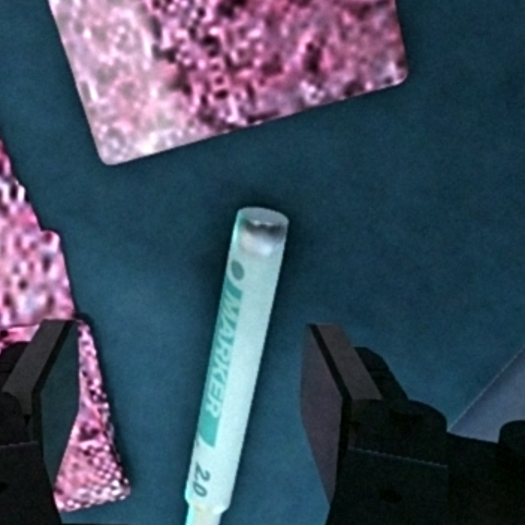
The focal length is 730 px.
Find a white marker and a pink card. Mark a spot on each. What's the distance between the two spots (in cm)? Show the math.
White marker: pixel (246, 319), depth ≈ 21.4 cm
Pink card: pixel (196, 30), depth ≈ 19.6 cm
Difference in the image plane ≈ 8.0 cm
Depth difference = 21.4 - 19.6 = 1.8 cm
Straight-line distance = sqrt(difference in the image plane^2 + depth difference^2) = sqrt(8.0^2 + 1.8^2) = 8.2 cm
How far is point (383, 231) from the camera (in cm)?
21.9
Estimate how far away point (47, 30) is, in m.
0.20
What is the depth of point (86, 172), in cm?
21.5
